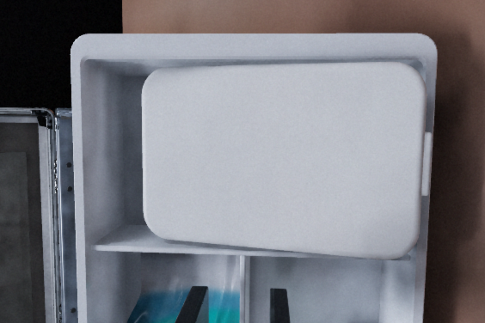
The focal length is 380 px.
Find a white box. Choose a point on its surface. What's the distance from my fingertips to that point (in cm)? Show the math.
Where the fingertips would meet: at (239, 309), depth ≈ 15.3 cm
White box: at (322, 152), depth ≈ 14.2 cm
Forward = object depth - fingertip depth = 14.2 - 15.3 = -1.1 cm
Right of the fingertips ≈ 3.2 cm
Down from the fingertips ≈ -6.4 cm
Straight-line distance = sqrt(forward^2 + right^2 + down^2) = sqrt((-1.1)^2 + 3.2^2 + (-6.4)^2) = 7.2 cm
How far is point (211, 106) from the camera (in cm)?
15.0
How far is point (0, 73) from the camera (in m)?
0.525
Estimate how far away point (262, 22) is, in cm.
26.9
